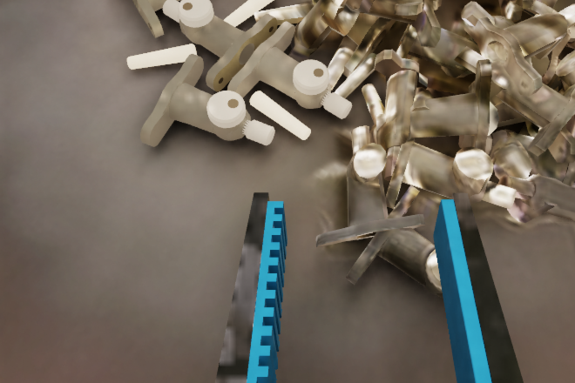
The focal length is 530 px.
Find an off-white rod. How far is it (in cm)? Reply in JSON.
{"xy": [137, 62], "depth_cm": 20.5}
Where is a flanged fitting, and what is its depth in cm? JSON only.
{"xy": [409, 255], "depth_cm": 16.8}
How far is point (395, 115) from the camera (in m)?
0.184
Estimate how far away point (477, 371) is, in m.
0.100
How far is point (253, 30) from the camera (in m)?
0.206
